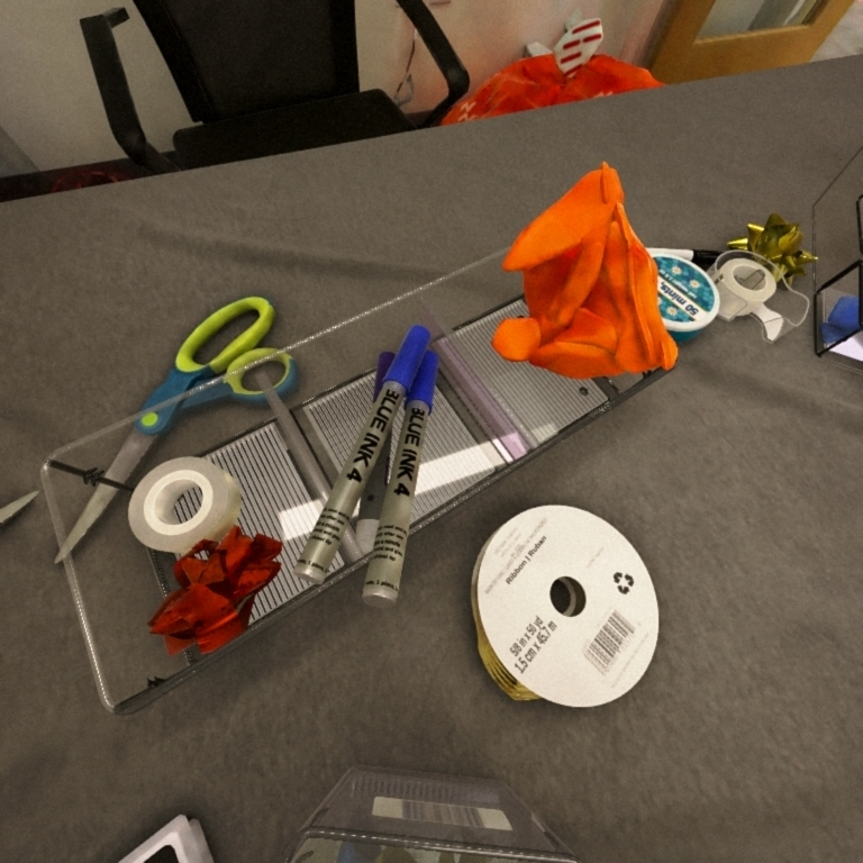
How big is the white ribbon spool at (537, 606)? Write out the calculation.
Physical size ≈ 10.1 cm
Edge pixels: (471, 606), (657, 606)
Size in pixels = 657 − 471 = 186 px
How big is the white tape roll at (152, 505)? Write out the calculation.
Physical size ≈ 5.5 cm
Edge pixels: (168, 460), (198, 548)
Size in pixels = √((198 − 168)² + (548 − 460)²) = 93 px
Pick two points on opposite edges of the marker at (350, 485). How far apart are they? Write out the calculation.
Physical size ≈ 11.9 cm
Edge pixels: (306, 580), (400, 381)
Size in pixels = √((400 − 306)² + (580 − 381)²) = 220 px
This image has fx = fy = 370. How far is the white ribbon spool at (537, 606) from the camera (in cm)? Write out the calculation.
Distance = focal length × physical size ÷ size in pixels = 370 × 10.1 ÷ 186 = 20.1 cm
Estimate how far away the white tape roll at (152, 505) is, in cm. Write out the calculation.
Distance = focal length × physical size ÷ size in pixels = 370 × 5.5 ÷ 93 = 21.9 cm
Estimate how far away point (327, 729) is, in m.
0.19
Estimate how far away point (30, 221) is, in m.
0.31
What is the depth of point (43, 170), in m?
1.22
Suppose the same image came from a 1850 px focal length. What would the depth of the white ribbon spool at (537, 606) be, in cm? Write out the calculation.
Distance = focal length × physical size ÷ size in pixels = 1850 × 10.1 ÷ 186 = 100.5 cm
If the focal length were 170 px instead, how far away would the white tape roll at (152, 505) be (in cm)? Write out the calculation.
Distance = focal length × physical size ÷ size in pixels = 170 × 5.5 ÷ 93 = 10.1 cm
